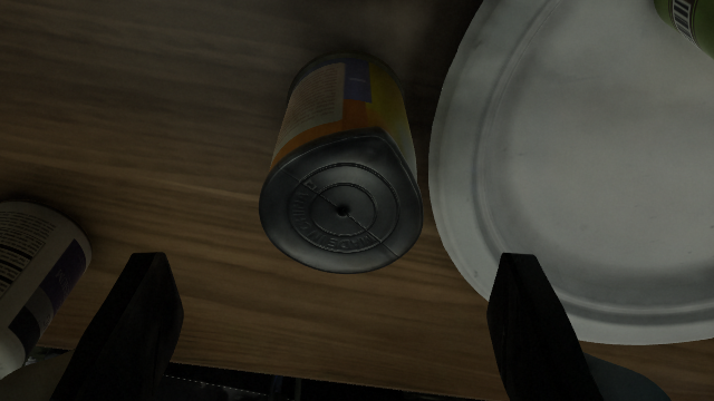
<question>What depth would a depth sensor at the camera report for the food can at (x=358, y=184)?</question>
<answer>0.120 m</answer>
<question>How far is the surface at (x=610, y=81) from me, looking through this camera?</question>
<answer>0.167 m</answer>
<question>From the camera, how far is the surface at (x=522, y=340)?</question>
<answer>0.086 m</answer>
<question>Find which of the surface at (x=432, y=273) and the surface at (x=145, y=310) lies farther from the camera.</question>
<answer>the surface at (x=432, y=273)</answer>
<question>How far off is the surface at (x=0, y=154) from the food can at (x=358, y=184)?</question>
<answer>0.159 m</answer>
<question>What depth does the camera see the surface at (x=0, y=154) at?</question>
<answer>0.188 m</answer>
